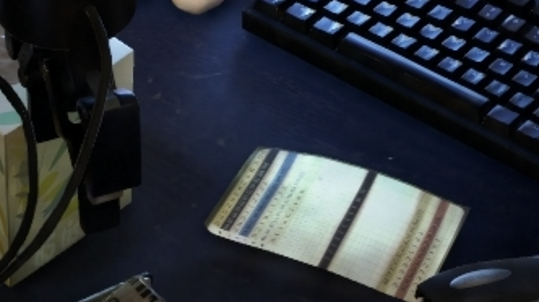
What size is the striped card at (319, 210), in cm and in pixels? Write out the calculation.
Real size ≈ 14.9 cm
Edges: (232, 180), (446, 255)
Apparent size = √((446 - 232)² + (255 - 180)²) = 227 px
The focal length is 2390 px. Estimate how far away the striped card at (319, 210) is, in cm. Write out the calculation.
Depth = focal length × real size / apparent size = 2390 × 14.9 / 227 = 156.9 cm
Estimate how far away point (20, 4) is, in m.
1.215
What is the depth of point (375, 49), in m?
1.633
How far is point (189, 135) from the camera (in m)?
1.603
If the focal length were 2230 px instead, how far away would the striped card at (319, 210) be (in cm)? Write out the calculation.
Depth = focal length × real size / apparent size = 2230 × 14.9 / 227 = 146.4 cm
